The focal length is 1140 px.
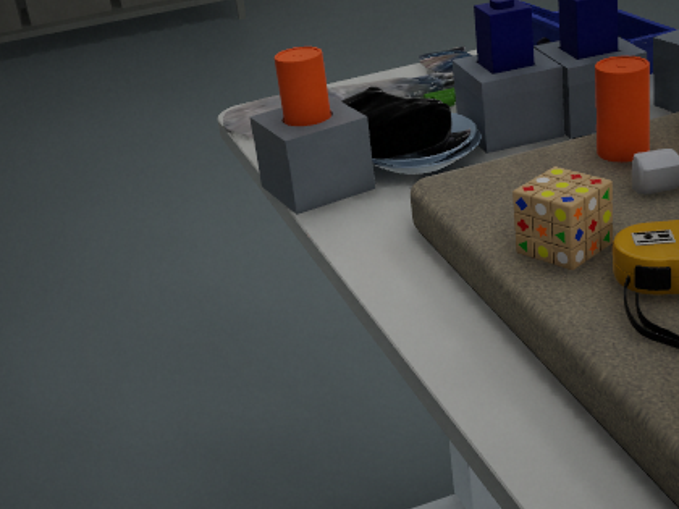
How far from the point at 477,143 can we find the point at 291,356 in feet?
3.742

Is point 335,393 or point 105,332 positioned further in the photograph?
point 105,332

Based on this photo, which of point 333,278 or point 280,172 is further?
point 280,172

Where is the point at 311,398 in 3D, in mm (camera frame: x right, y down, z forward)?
(-53, 269, 2129)

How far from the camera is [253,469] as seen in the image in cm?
196.1

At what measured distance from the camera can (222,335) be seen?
2.374 meters

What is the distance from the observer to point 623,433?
0.742 m

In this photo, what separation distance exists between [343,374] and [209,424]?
276 mm

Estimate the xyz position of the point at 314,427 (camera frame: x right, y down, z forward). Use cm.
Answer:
(-4.5, 31.0, 204.7)

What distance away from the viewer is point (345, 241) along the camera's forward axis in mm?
1082

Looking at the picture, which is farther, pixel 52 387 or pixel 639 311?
pixel 52 387

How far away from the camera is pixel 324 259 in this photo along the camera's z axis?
3.493 feet

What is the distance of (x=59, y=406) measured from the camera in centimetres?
221.2

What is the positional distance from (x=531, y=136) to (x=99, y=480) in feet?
3.650

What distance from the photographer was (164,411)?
7.061ft

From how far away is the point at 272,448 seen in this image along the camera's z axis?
2007 mm

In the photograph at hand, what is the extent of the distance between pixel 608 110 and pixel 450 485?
0.973m
